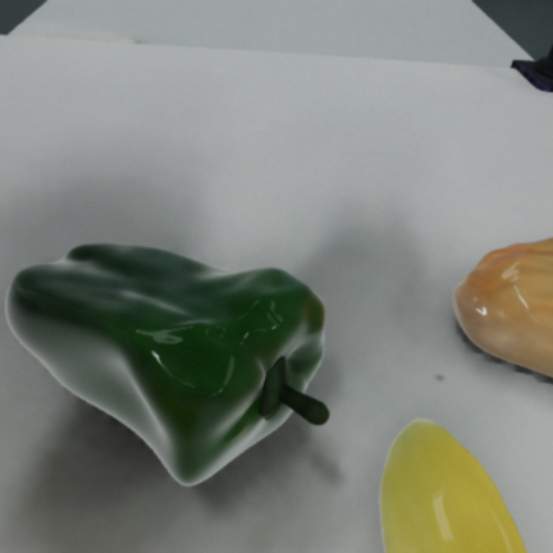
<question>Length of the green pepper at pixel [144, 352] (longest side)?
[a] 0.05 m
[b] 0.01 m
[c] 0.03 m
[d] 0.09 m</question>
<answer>[d]</answer>
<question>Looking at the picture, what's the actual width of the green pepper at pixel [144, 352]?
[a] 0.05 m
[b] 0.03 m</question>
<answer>[a]</answer>
